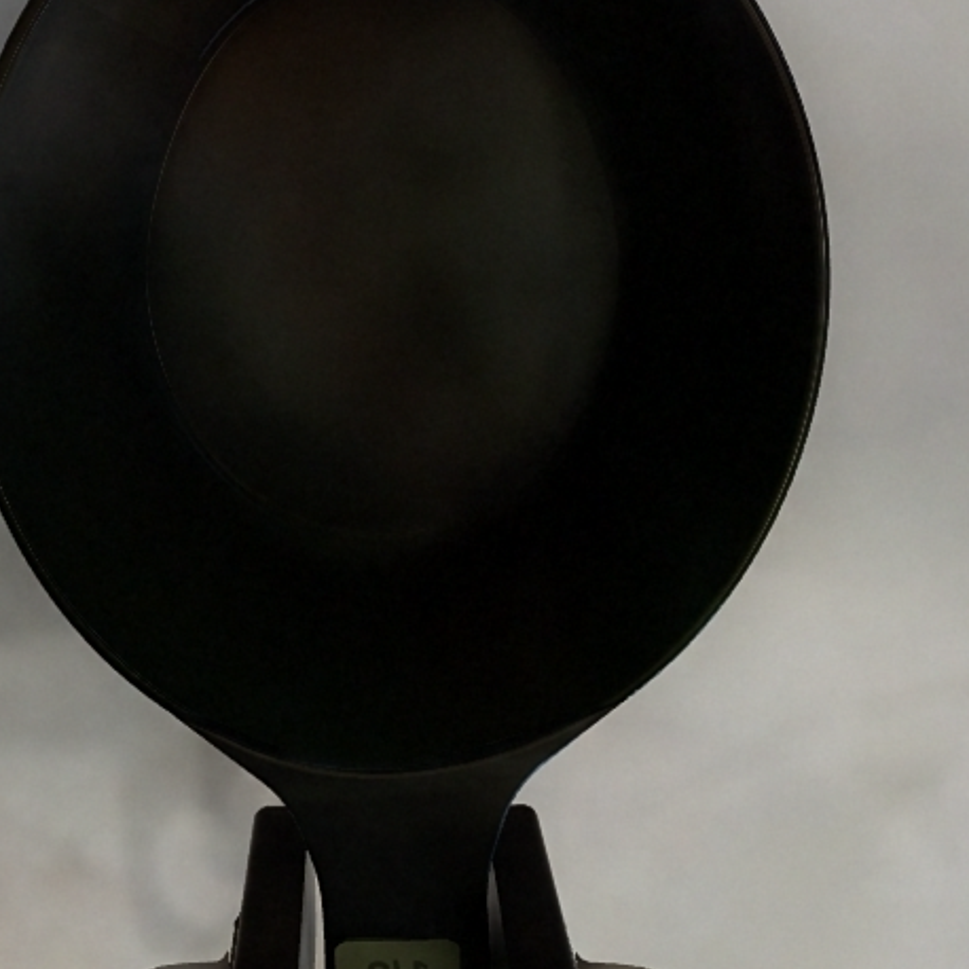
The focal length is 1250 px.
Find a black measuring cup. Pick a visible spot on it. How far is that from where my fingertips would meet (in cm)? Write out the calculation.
Where the fingertips would meet: pixel (394, 869), depth ≈ 15.6 cm
Black measuring cup: pixel (485, 453), depth ≈ 15.7 cm
Ahead = object depth - fingertip depth = 15.7 - 15.6 = 0.1 cm
Right of the fingertips ≈ 1.1 cm
Down from the fingertips ≈ -5.2 cm
Straight-line distance = √(ahead² + right² + down²) = √(0.1² + 1.1² + (-5.2)²) = 5.3 cm
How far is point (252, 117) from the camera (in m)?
0.142
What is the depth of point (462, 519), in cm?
16.0
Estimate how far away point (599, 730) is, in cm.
20.6
